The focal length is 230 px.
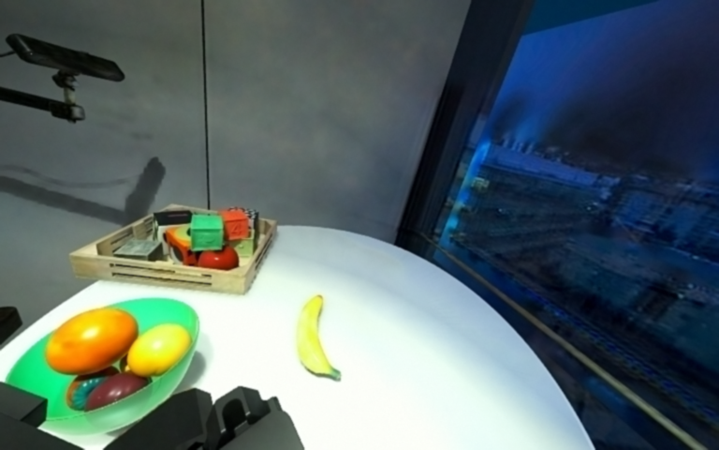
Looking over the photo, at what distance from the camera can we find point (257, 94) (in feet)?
2.785

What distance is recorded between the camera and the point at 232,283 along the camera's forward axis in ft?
1.517

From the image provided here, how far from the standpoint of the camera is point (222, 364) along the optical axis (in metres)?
0.346

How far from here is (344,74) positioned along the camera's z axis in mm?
926

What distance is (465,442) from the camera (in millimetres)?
324

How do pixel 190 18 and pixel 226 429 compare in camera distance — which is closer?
pixel 226 429

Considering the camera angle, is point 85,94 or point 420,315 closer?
point 420,315

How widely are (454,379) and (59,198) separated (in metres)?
1.289

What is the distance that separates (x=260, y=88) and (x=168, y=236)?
639 millimetres

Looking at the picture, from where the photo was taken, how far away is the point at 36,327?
0.336 meters

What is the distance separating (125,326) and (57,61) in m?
0.535

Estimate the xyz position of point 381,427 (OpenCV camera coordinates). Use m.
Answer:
(0.031, 0.281, 0.318)

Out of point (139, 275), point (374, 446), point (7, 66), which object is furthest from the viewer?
point (7, 66)

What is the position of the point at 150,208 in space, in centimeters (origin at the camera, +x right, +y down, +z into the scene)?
(-80.5, -6.3, 87.8)

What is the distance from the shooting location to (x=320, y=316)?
472mm

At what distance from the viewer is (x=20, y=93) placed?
1.530ft

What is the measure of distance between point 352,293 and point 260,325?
0.706 feet
